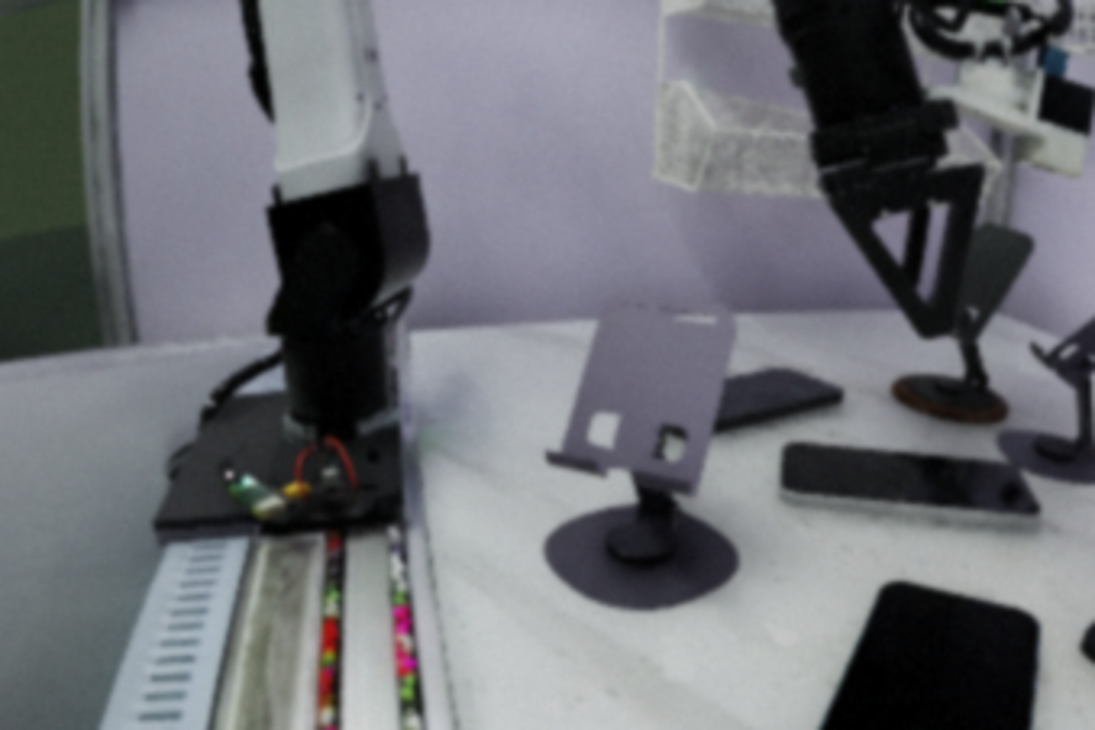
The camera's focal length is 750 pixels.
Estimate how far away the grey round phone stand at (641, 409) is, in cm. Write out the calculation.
Real size ≈ 13.3 cm
Edge pixels: (641, 291), (641, 609)
Apparent size = 609 - 291 = 318 px
Distance from the camera = focal length × real size / apparent size = 750 × 13.3 / 318 = 31.4 cm
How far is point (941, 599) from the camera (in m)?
0.285
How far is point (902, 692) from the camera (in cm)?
23.6
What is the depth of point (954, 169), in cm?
26.3
